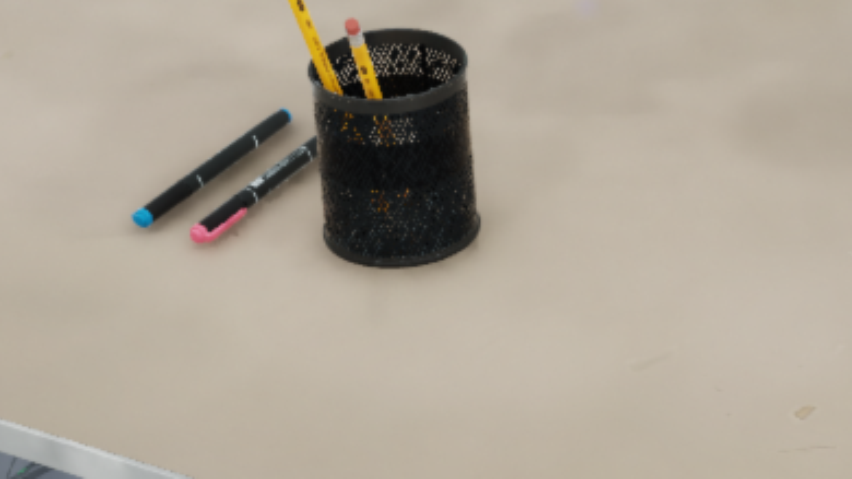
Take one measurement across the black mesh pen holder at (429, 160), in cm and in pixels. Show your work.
Real span ≈ 12.7 cm
Edges: (384, 28), (404, 267)
Span in pixels = sqrt((404 - 384)^2 + (267 - 28)^2) = 240 px
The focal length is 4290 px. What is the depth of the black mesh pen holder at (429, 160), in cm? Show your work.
Distance = focal length * real span / span in pixels = 4290 * 12.7 / 240 = 227.0 cm
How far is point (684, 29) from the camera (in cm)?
243.3
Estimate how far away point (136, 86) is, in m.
2.419
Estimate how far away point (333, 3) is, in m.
2.497
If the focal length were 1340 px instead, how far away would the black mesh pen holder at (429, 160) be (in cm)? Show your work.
Distance = focal length * real span / span in pixels = 1340 * 12.7 / 240 = 70.9 cm
